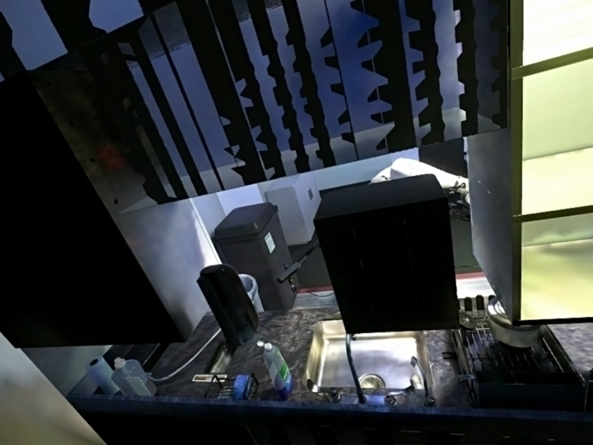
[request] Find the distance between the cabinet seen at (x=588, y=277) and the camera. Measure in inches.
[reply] The depth is 30.0 inches.
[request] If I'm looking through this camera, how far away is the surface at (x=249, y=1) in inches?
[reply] About 21.2 inches.
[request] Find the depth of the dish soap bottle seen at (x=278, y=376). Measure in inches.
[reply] Close to 46.2 inches.
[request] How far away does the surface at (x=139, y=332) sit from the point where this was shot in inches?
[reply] Estimated at 41.7 inches.
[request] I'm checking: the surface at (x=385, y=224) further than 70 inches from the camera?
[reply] no
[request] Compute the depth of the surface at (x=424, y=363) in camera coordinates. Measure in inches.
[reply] Approximately 52.8 inches.
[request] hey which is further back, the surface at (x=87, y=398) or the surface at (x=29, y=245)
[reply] The surface at (x=87, y=398) is deeper.
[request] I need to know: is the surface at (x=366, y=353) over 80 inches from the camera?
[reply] no
